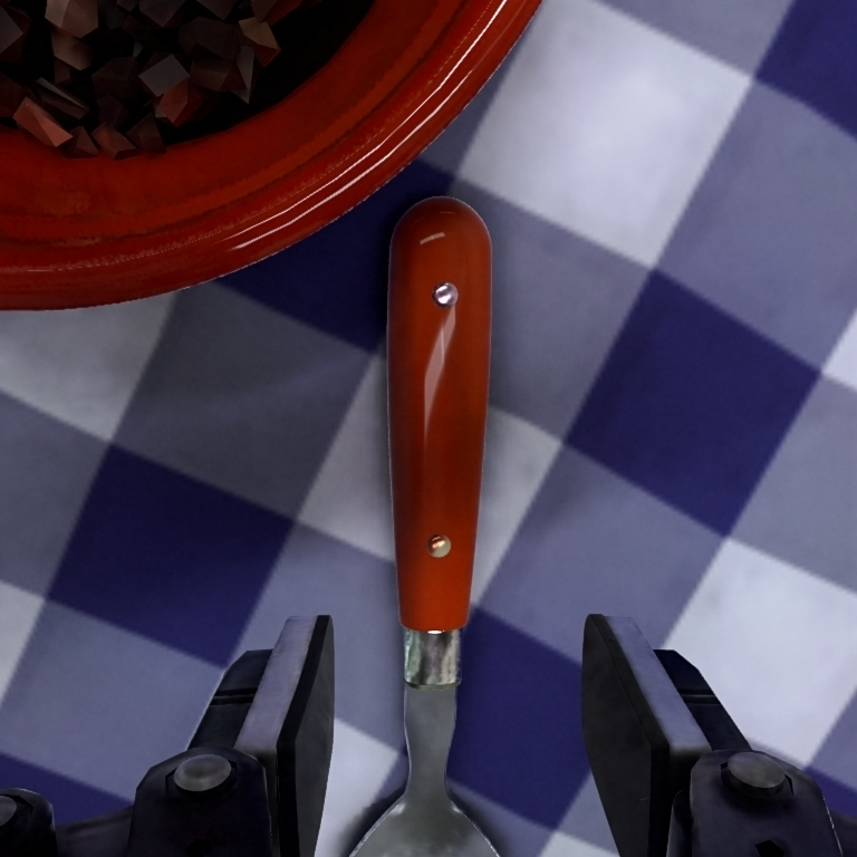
[request] What translation, sideways and vertical only, points the jaws at the red handled spoon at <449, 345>?
A) 0.001 m to the left / 0.047 m down B) 0.001 m to the left / 0.047 m up
[reply] B
[request] For a straight-on approach to the point at <681, 6>, what lateral and vertical repositioning does the gripper need first?
A) 0.043 m to the right / 0.110 m up B) 0.043 m to the left / 0.110 m up C) 0.043 m to the right / 0.110 m down D) 0.043 m to the left / 0.110 m down
[reply] A
[request] In gripper terms, how much left/right and up/down until the tool tip points at the point at <339, 77>?
A) 0.020 m to the right / 0.094 m down B) 0.020 m to the right / 0.094 m up C) 0.020 m to the left / 0.094 m down D) 0.020 m to the left / 0.094 m up
[reply] D
[request] Which side of the fingers is the point at <789, 647> on, and how far over?
A) 0.077 m to the right B) 0.077 m to the left
[reply] A
